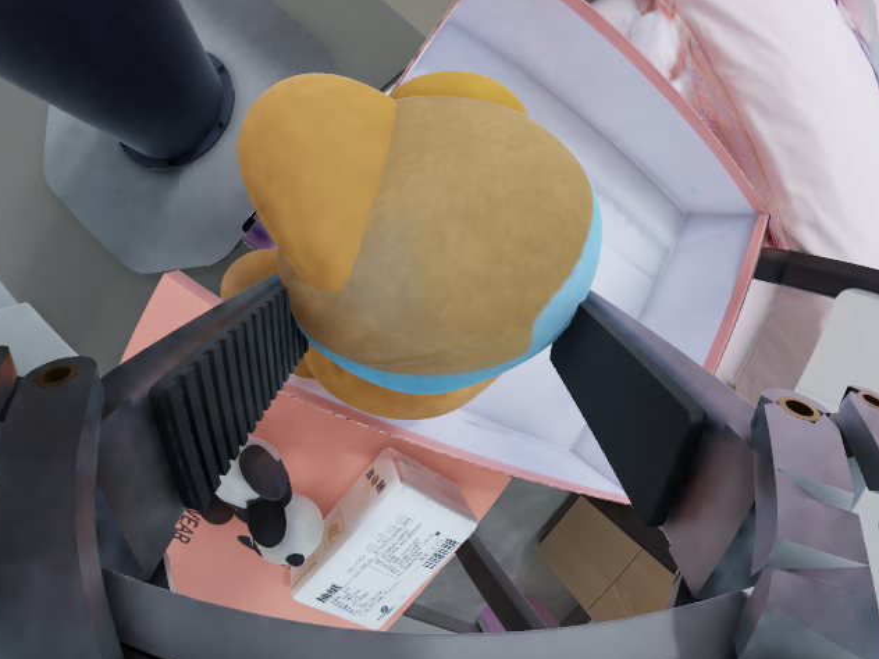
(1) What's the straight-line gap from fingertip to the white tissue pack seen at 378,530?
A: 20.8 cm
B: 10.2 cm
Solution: A: 20.8 cm
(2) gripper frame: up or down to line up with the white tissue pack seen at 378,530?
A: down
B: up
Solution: A: down
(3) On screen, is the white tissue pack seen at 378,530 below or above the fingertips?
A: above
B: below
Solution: B: below
